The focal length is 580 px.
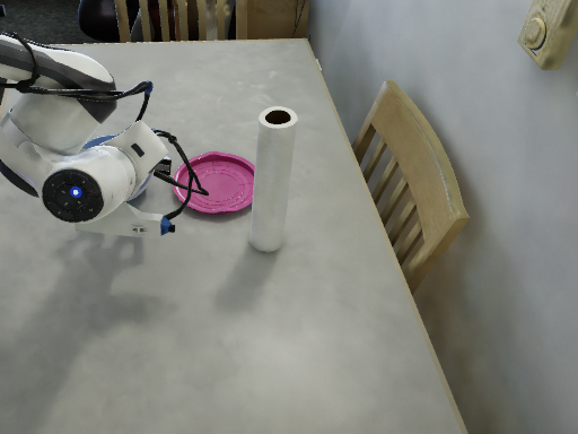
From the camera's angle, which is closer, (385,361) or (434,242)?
(385,361)

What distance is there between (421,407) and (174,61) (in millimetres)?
1036

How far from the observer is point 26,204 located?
1.09 metres

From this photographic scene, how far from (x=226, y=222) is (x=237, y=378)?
326 mm

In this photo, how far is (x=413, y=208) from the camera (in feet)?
3.70

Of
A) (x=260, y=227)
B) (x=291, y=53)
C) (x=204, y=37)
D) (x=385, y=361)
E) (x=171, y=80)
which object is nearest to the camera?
(x=385, y=361)

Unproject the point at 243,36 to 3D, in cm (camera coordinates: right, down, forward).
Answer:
(-15.7, -62.0, 200.2)

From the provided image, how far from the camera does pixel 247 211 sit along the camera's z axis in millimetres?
1124

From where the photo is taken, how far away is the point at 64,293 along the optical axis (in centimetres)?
95.9

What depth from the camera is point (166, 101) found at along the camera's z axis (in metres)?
1.36

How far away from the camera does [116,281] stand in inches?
38.72

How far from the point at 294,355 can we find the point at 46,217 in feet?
1.74

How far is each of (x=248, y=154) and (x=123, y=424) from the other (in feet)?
2.04

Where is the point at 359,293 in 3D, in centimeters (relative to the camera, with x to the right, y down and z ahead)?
(12.2, 13.2, 100.7)

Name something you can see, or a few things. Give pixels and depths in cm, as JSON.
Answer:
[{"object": "wooden chair", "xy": [444, 224], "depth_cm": 99.2}, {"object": "white paper roll", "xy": [264, 196], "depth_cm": 95.7}]

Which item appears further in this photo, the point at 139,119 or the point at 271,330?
the point at 271,330

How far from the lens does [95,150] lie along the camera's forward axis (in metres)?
0.77

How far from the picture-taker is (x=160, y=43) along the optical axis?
1.53 meters
